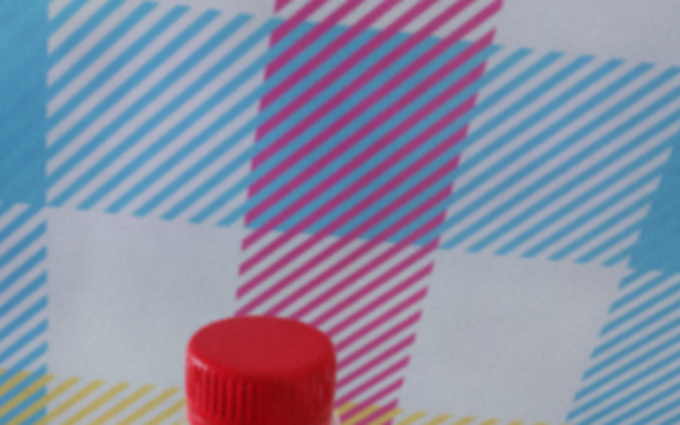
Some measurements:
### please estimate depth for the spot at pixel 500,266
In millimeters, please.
~329 mm

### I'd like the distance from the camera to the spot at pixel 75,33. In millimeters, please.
~267 mm

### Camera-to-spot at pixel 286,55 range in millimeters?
~283 mm

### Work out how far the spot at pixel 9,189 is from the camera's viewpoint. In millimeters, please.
~282 mm

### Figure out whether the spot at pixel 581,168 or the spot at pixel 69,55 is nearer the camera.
the spot at pixel 69,55

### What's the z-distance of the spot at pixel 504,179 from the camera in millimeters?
~315 mm

